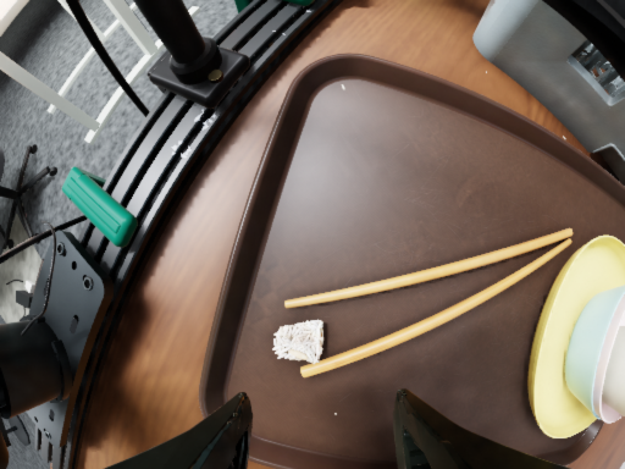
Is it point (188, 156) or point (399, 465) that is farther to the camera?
point (188, 156)

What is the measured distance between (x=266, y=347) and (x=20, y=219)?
1.894 metres

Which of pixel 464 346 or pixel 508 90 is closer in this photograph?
pixel 464 346

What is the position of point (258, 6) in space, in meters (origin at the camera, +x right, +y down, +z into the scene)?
(-0.048, -0.202, 0.186)

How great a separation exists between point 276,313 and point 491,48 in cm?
28.6

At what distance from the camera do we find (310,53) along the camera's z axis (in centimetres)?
19.3

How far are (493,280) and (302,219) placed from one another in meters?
0.141

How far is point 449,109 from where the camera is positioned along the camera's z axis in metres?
0.180

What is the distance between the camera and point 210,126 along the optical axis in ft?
0.546

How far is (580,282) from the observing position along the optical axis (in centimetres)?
15.9

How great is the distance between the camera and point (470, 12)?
19.9 centimetres

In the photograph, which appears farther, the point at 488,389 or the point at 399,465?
the point at 488,389

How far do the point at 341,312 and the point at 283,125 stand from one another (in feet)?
0.404

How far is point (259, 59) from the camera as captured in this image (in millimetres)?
172

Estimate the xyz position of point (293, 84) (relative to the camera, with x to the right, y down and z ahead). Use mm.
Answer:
(-13, -101, 169)

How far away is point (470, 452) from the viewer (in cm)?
3.8

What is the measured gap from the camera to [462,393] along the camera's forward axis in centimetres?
15.8
